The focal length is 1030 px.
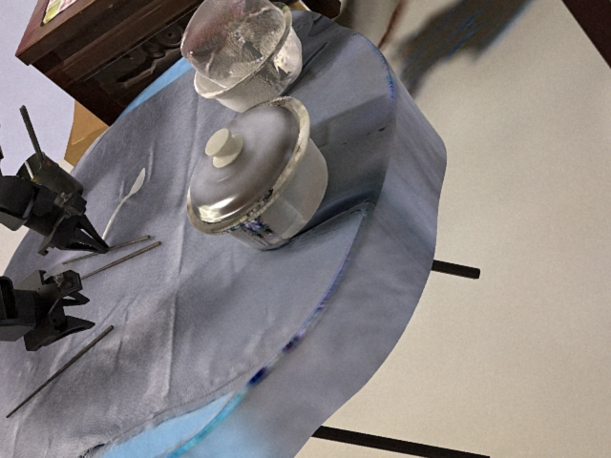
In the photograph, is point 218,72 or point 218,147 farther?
point 218,72

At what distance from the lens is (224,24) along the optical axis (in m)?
1.60

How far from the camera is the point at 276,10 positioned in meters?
1.62

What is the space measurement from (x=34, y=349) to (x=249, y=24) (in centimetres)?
58.6

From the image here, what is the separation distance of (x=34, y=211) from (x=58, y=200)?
0.881ft

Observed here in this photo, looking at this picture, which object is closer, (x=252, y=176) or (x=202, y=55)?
(x=252, y=176)

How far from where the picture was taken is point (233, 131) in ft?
4.74

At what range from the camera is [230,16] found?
159.8 cm

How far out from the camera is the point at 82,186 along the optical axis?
1.98 m

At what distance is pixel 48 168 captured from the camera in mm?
1922

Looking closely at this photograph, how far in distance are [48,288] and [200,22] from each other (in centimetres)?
50.0

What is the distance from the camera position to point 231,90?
63.70 inches

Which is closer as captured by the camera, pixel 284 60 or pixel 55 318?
pixel 55 318

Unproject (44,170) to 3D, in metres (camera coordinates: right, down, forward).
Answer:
(-0.488, -0.110, 1.914)

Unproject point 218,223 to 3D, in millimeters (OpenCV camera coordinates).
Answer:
(-117, -7, 1379)

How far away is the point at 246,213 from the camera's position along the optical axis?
1.35 m

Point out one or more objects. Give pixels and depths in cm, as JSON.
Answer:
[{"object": "pot lid", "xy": [241, 181], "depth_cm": 136.4}, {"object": "cooking pot", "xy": [286, 204], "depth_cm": 138.0}, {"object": "chopstick", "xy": [106, 267], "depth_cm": 173.0}]

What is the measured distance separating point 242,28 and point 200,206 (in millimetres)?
334
